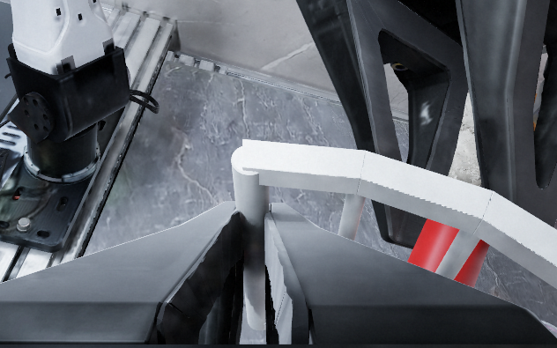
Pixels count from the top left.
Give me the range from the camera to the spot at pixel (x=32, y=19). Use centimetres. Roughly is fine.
38
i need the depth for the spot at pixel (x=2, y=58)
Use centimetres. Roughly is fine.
62
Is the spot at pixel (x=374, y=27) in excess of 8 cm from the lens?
Yes
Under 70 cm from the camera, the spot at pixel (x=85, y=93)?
Yes
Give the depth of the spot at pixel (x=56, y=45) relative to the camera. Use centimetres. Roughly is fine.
38
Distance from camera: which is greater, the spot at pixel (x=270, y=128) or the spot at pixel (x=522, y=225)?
spot at pixel (x=270, y=128)
